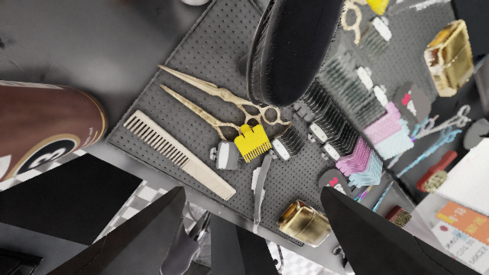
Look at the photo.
Is the cream comb seen at 220,188 left or right of the robot hand?
=> left
From where the fingers are now, what move reaches the black brush seen at 276,56? Give all three directions.
=> right: 0.013 m / up: 0.074 m / forward: 0.023 m
How much lateral travel brings the tool tip in line with the black rubber mat seen at 208,136?
=> left: 0.057 m
the gold scissors seen at 182,100 less than 0.075 m from the end effector fingertips
(yes/no)
=> no
Which ways, and how much each, should the gripper shift so its fingertips land on the spot at 10,121?
=> left: 0.153 m / up: 0.037 m / forward: 0.022 m
How much should the hand move in the plane perpendicular to the gripper's axis to point right at the spot at 24,250?
=> left: 0.308 m / down: 0.156 m
